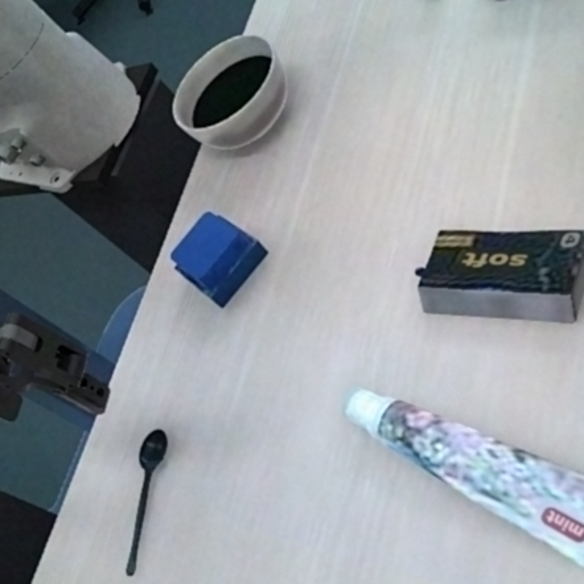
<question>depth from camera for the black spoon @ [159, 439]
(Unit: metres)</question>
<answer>0.688 m</answer>
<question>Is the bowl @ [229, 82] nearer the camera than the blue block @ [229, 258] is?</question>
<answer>nope</answer>
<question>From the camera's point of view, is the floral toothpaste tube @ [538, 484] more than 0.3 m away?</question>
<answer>yep</answer>
